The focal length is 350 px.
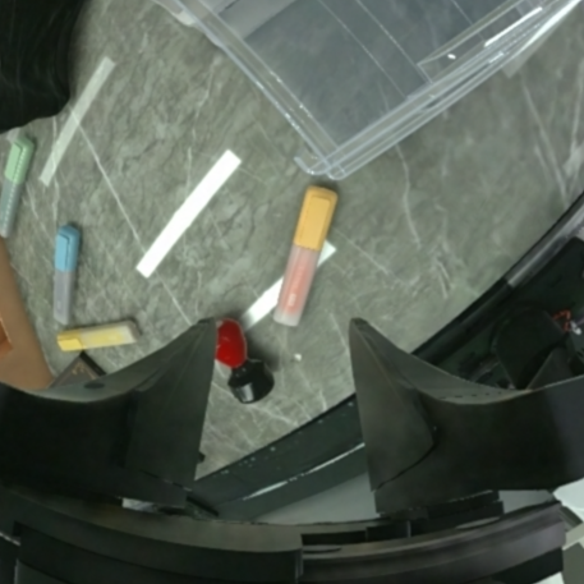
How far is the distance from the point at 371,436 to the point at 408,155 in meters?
0.201

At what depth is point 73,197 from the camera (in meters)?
0.271

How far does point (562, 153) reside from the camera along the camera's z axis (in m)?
0.212

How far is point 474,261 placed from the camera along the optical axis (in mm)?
265

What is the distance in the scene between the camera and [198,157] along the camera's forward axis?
0.246 m

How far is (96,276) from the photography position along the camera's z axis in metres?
0.308

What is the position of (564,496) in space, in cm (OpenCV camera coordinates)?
(16.4, 13.0, 13.9)

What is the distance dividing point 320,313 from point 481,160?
18.6 centimetres

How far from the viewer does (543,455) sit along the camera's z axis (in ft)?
0.105

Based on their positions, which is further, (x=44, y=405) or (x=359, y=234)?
(x=359, y=234)

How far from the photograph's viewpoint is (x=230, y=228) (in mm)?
271

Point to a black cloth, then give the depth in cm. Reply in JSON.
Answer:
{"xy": [27, 4], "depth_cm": 15.9}

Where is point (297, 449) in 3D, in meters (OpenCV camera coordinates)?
(0.008, 0.191, 0.391)

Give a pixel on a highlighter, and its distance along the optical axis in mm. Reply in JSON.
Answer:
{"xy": [306, 262], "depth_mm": 263}

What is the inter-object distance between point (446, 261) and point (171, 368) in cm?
24.3

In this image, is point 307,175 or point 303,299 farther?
point 303,299

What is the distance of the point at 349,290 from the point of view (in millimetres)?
288

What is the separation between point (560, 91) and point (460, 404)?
0.294 m

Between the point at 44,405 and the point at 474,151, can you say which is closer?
the point at 44,405
